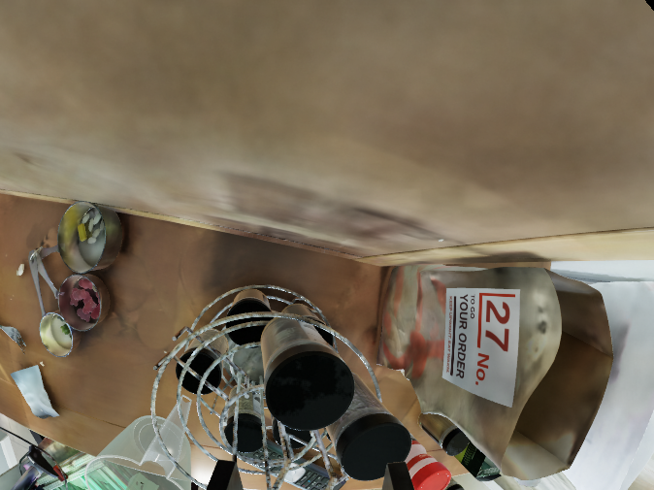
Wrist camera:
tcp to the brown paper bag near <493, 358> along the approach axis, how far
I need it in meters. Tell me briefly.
0.060 m.
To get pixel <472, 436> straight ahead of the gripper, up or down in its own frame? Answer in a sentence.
To aim directly at pixel <472, 436>, the end effector must shift, in its own frame, down.
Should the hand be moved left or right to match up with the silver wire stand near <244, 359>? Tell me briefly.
Easy: left.
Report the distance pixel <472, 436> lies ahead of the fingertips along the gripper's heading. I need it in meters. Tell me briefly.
Approx. 0.057 m.
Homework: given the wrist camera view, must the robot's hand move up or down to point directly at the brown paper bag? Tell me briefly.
Needs to go up.
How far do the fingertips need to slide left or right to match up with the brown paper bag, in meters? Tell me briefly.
Roughly 0.109 m right for the brown paper bag.
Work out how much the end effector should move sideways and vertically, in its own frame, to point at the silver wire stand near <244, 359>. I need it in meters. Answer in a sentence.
It's 0.093 m left and 0.070 m down in the gripper's frame.
